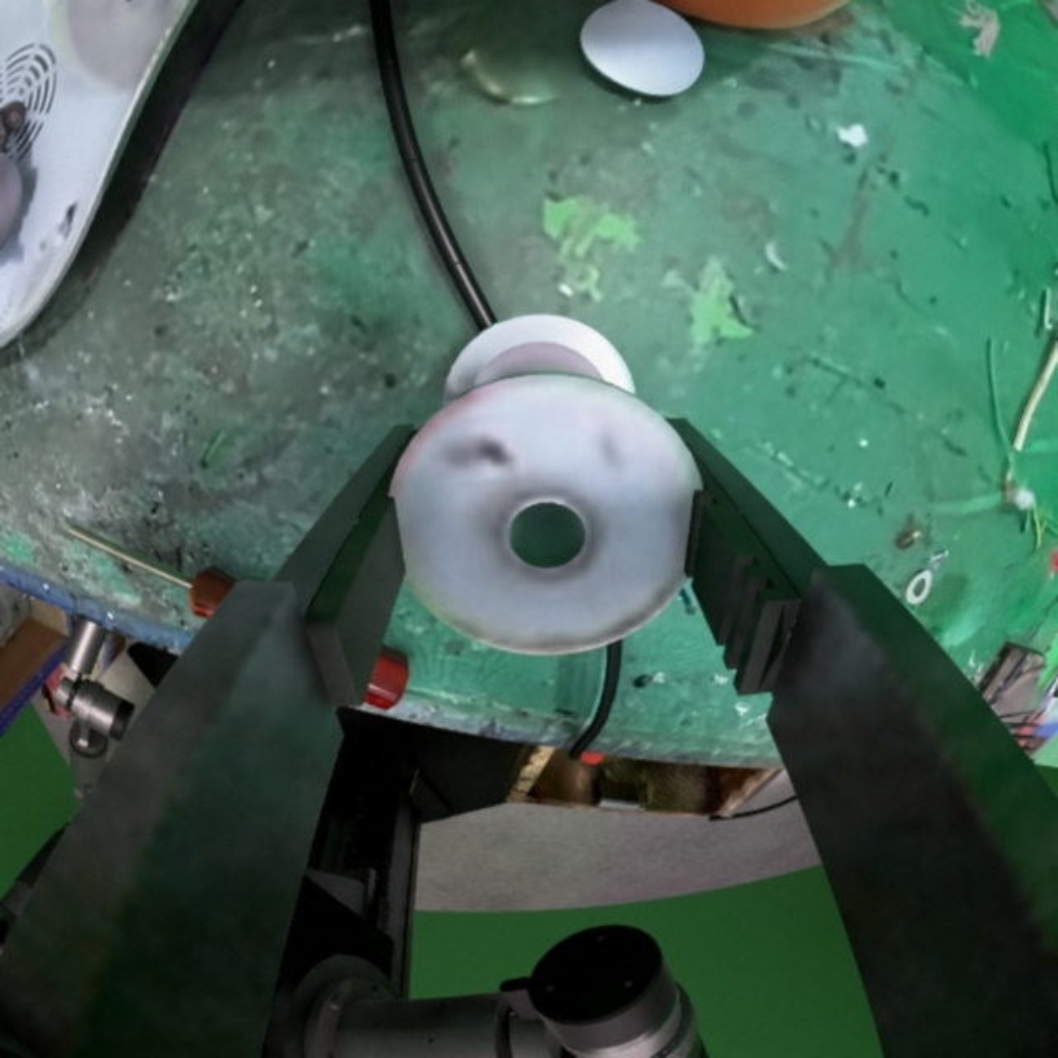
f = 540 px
### How wide is the white spool, so I know how far to open the claw?
(A) 1.9 centimetres
(B) 8.5 centimetres
(C) 4.0 centimetres
(D) 0.9 centimetres
C

### How far does the white spool at (587, 505) sit from the red screwdriver at (205, 582)?
(A) 4.1 centimetres
(B) 2.0 centimetres
(C) 17.2 centimetres
(D) 8.4 centimetres
C

### The black cord at (420, 174) is how far from the camera?
(A) 24.4 centimetres
(B) 13.8 centimetres
B

### Camera distance of the red screwdriver at (205, 582)?
(A) 37.3 centimetres
(B) 17.8 centimetres
(C) 8.5 centimetres
B

